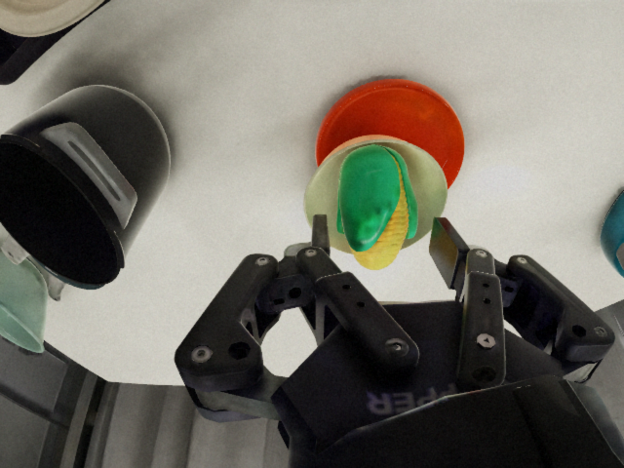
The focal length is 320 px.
The black pot @ <115, 175> sits 11.7 centimetres from the camera.
The camera sees the surface at <0, 64> at a depth of 11.7 centimetres.
The straight-line distance between the black pot @ <115, 175> and the surface at <54, 232> is 12.7 centimetres.
The camera depth at the surface at <169, 26> is 14.2 centimetres.
The surface at <381, 68> is at a depth of 16.0 centimetres.
